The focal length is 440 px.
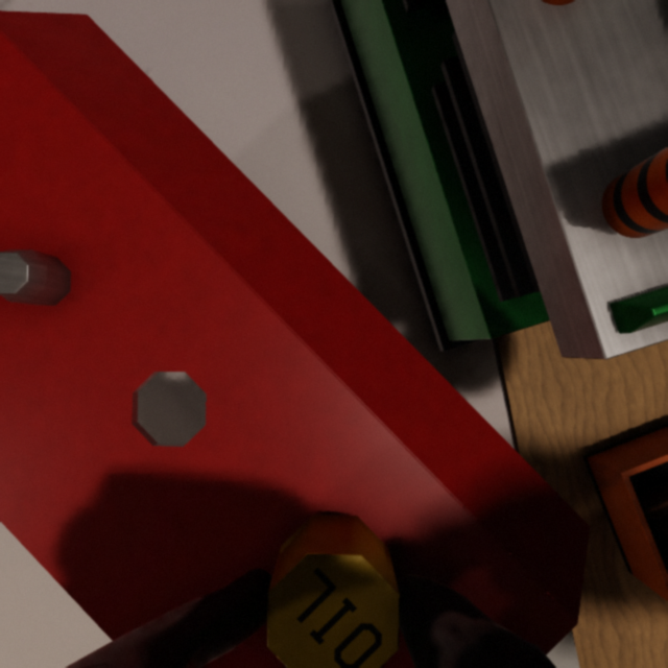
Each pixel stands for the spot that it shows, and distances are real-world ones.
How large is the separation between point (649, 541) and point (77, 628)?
27.4 cm

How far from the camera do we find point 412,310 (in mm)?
227

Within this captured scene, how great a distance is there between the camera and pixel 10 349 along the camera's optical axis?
10.9 centimetres

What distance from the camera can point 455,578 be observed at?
10.7cm

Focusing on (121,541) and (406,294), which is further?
(406,294)

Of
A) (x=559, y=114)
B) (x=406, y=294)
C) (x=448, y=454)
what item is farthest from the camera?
(x=406, y=294)

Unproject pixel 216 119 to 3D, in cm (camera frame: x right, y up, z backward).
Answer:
(-6.1, 11.1, -22.9)

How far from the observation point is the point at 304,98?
0.753ft

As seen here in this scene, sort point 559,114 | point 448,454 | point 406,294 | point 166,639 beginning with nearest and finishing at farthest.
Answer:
point 166,639
point 559,114
point 448,454
point 406,294

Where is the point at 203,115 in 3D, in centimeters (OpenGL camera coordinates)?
(-6.8, 11.3, -22.9)

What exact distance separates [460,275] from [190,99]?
169 millimetres

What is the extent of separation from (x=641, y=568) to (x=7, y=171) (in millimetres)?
289

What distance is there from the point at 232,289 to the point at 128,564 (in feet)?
0.234

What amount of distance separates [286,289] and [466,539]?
76mm

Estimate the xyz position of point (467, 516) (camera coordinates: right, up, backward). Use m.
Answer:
(0.032, -0.044, -0.107)

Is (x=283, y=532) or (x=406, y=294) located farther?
(x=406, y=294)

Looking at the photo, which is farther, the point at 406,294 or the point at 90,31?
the point at 406,294

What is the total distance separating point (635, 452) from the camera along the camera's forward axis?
0.207 meters

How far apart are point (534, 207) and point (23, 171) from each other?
124 mm

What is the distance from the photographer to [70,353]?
0.109 m

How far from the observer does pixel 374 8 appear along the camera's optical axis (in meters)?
0.175

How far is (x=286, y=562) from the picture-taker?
0.094 meters

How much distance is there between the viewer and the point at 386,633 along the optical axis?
0.285ft
